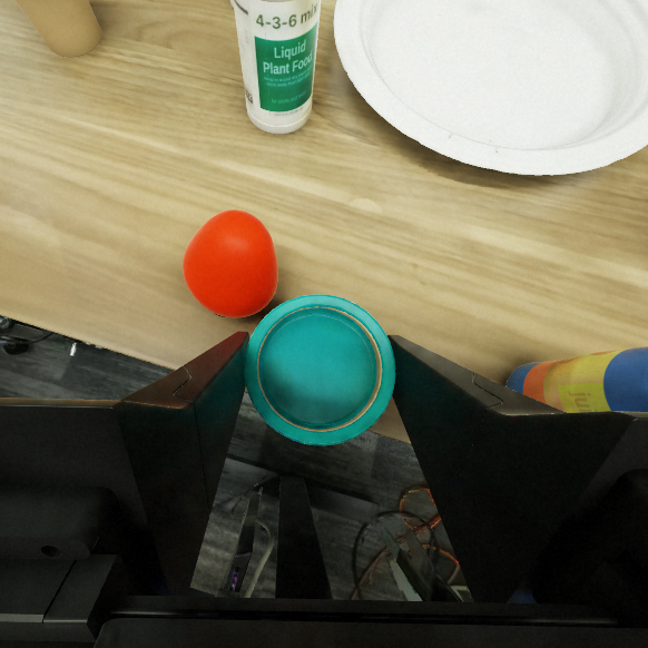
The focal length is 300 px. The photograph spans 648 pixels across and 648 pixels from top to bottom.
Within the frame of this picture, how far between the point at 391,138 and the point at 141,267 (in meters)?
0.173

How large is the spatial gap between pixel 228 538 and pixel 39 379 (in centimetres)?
95.5

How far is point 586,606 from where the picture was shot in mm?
46

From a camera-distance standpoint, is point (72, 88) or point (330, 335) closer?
point (330, 335)

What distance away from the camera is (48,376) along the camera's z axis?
3.474 feet

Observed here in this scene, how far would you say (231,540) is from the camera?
1.025m

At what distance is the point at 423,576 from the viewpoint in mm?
389

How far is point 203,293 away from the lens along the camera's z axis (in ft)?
0.408

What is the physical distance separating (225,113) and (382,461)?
3.962 feet

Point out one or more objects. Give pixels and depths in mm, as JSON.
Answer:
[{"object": "white plate", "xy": [470, 26], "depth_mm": 232}, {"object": "orange lid container", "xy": [65, 26], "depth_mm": 170}, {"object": "red rounded toy", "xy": [248, 271], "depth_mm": 120}]

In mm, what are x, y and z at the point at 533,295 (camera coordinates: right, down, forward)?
(112, -16, 183)

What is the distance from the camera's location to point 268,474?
3.598 ft

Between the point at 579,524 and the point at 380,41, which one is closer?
the point at 579,524

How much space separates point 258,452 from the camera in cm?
111.0

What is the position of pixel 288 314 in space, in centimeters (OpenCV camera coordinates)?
(-1.4, -0.3, 10.5)

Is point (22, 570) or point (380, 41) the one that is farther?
point (380, 41)

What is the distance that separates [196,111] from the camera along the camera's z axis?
0.187 m

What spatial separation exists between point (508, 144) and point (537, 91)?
0.166 ft
